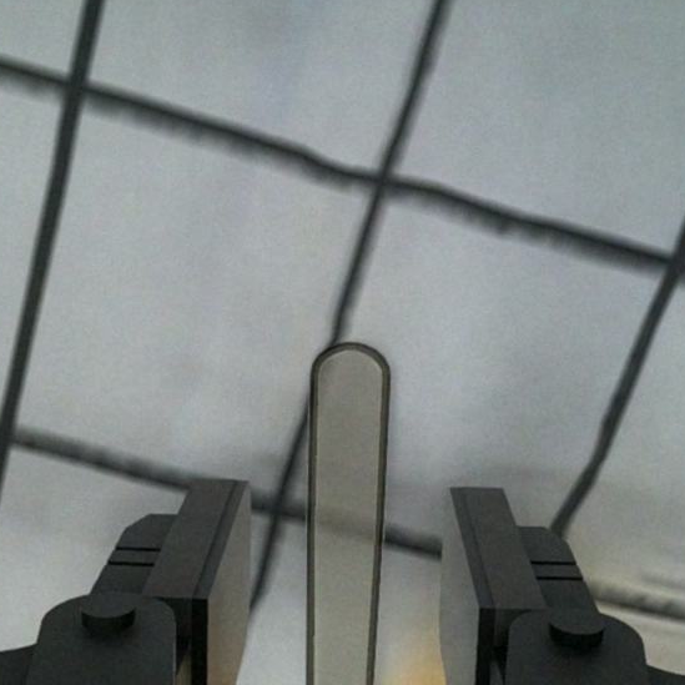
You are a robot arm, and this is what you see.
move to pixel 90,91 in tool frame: left: 3.0 centimetres, then up: 5.8 centimetres, then forward: 0.8 centimetres
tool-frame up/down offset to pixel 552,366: up: 2.3 centimetres
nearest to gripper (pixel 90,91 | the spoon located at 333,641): the spoon
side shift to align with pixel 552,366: right: 2.6 centimetres
